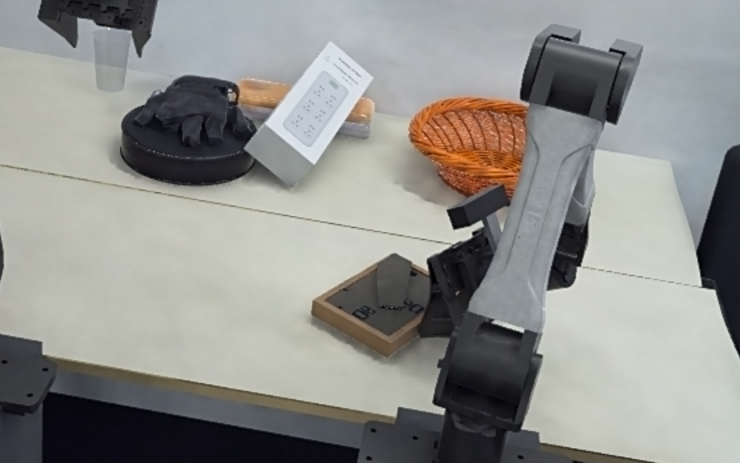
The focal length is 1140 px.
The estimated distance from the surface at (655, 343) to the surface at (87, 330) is 0.72m.
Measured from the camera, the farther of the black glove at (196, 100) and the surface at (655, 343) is the black glove at (196, 100).
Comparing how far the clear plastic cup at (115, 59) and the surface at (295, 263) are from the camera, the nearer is the surface at (295, 263).
